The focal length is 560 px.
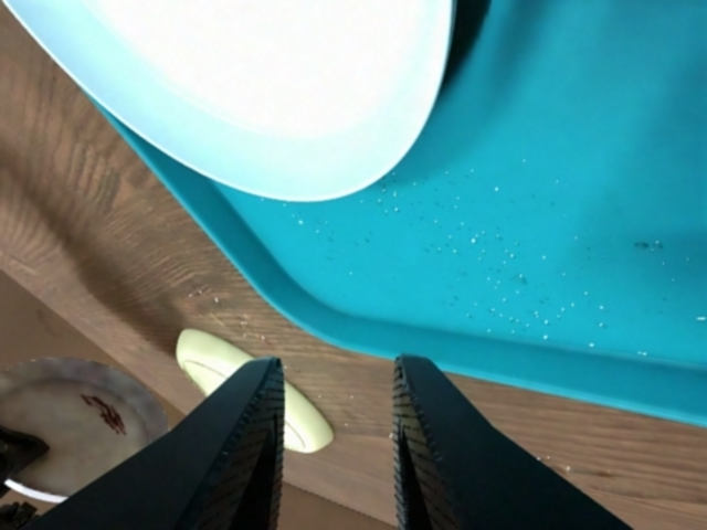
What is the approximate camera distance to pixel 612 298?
19.1 cm

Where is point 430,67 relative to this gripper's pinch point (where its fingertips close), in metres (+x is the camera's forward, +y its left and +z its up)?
(0.038, -0.022, 0.071)

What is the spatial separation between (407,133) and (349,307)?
0.16 meters

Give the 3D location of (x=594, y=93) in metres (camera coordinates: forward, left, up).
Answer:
(0.139, -0.059, 0.042)

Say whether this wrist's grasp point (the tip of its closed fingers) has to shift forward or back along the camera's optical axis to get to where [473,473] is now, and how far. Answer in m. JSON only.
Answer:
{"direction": "back", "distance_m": 0.048}

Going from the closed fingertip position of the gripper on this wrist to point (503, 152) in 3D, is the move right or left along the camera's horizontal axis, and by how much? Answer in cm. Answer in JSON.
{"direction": "right", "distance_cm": 4.7}

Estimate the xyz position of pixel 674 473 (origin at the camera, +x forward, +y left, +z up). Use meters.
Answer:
(0.261, -0.148, -0.096)

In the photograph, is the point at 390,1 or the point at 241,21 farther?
the point at 241,21

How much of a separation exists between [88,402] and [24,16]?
495 mm

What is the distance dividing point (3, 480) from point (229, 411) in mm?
498

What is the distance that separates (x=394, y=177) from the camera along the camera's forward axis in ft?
0.67

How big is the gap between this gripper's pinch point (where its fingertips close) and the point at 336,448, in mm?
509

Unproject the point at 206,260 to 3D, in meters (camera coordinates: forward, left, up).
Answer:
(0.376, 0.098, 0.003)

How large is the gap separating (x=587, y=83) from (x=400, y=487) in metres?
0.10

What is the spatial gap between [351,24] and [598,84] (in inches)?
2.63

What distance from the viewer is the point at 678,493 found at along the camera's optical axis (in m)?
0.27

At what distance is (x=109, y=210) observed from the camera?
15.88 inches

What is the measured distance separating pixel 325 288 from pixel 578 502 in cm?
25.5

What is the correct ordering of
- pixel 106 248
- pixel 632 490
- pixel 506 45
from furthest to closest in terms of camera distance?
1. pixel 106 248
2. pixel 632 490
3. pixel 506 45

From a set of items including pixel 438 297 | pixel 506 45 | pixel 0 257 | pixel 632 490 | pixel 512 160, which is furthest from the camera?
pixel 0 257

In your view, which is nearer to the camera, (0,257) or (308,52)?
(308,52)

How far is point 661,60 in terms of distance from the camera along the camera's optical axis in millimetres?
125

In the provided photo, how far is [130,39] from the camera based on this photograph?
0.22 meters

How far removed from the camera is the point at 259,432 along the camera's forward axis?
0.08m

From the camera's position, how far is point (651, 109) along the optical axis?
0.14m

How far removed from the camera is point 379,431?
0.46 metres

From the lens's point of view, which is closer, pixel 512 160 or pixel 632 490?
pixel 512 160
